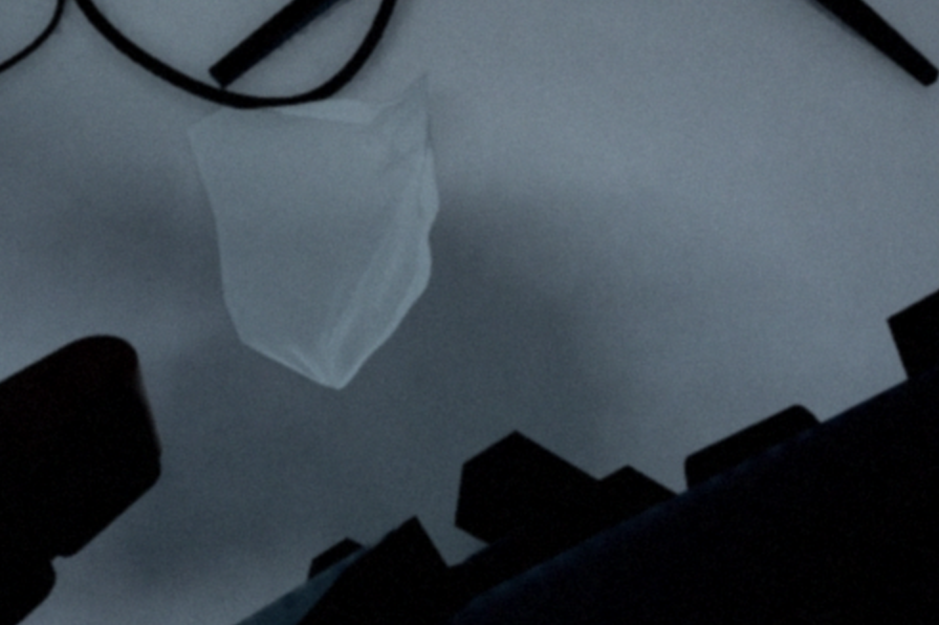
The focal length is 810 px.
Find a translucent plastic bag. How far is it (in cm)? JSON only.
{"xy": [358, 264], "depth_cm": 24.5}
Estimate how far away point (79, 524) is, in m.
0.13
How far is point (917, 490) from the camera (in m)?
0.02
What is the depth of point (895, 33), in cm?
38.0
